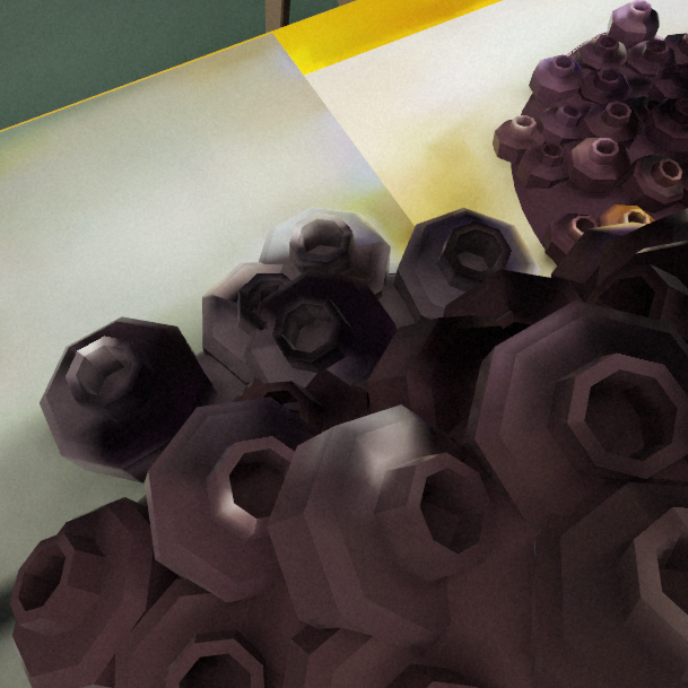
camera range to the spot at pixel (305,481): 5 inches
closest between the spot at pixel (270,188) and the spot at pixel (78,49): the spot at pixel (270,188)
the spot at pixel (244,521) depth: 5 inches
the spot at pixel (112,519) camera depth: 6 inches
